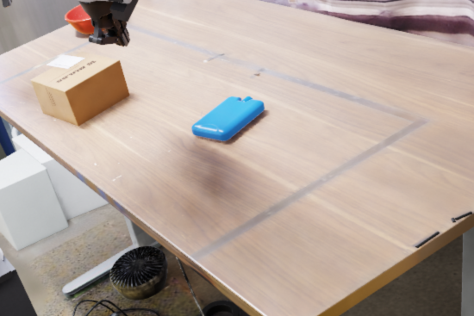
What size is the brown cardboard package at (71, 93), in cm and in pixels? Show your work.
True size ≈ 21.5 cm
Endpoints: (42, 110), (121, 65)
Apparent size = √((121 - 42)² + (110 - 65)²) = 91 px
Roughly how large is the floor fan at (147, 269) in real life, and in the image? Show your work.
True size ≈ 20.3 cm
Endpoints: (113, 287), (167, 260)
Apparent size = √((167 - 113)² + (287 - 260)²) = 60 px
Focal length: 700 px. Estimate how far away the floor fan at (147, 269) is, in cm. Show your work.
Distance from the camera = focal length × true size / apparent size = 700 × 20.3 / 60 = 236.8 cm
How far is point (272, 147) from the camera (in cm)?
125.1
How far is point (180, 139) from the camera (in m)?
1.365
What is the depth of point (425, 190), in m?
1.041
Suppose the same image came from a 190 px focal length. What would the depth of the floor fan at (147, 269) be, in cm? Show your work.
Distance from the camera = focal length × true size / apparent size = 190 × 20.3 / 60 = 64.3 cm
